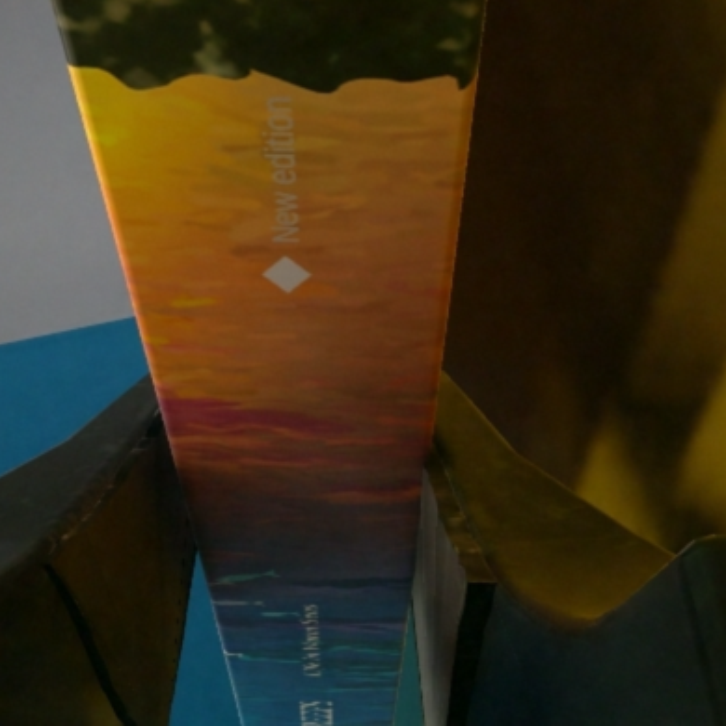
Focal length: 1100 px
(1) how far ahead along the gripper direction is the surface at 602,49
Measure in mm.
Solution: 10 millimeters
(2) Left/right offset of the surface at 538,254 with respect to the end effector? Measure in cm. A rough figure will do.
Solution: 3 centimeters right
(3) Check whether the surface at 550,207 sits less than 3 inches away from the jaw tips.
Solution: yes
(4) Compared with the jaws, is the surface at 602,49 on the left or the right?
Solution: right
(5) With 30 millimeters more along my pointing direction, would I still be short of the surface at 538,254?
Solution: no
